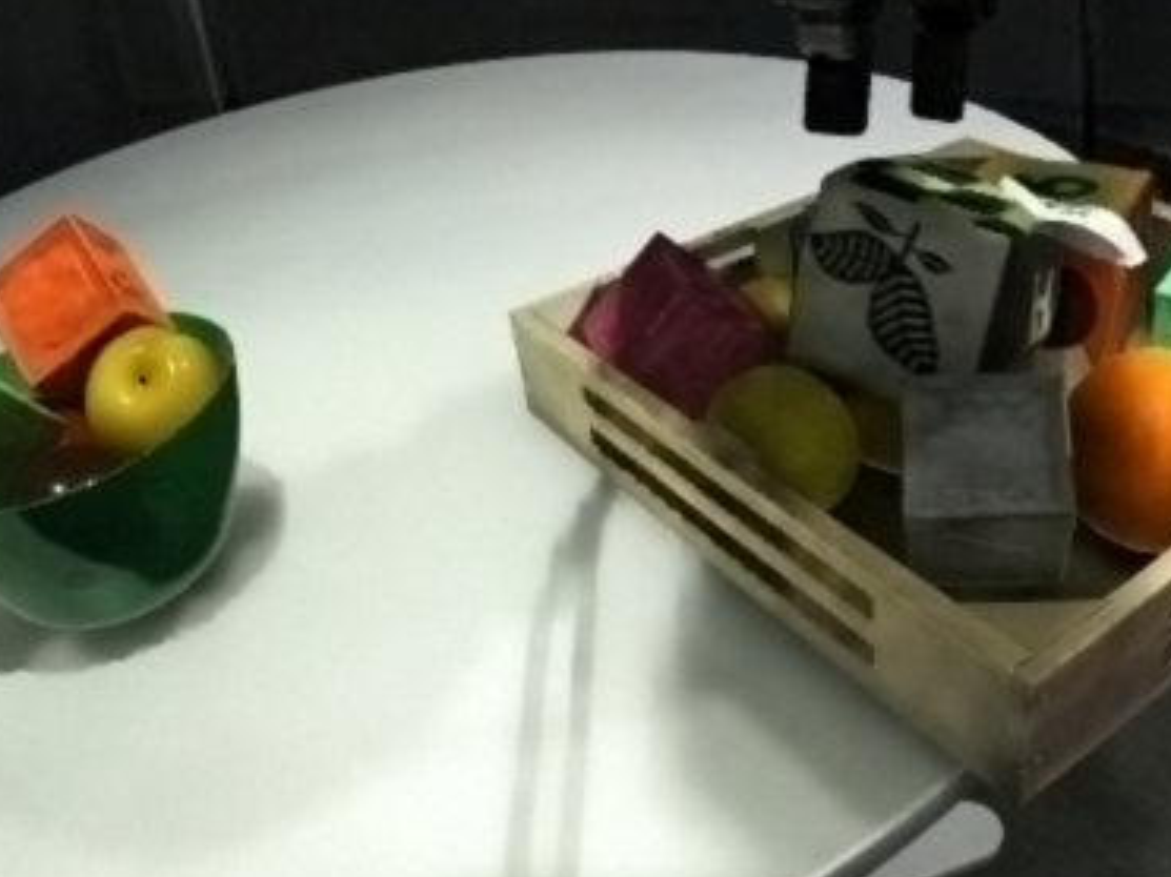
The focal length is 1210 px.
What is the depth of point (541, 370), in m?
0.516
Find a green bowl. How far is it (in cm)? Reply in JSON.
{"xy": [118, 525], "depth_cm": 39.3}
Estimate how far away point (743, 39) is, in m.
1.602
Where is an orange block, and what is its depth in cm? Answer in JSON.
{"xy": [33, 313], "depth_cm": 44.0}
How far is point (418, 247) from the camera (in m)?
0.738
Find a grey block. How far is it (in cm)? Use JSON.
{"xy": [954, 500], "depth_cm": 37.2}
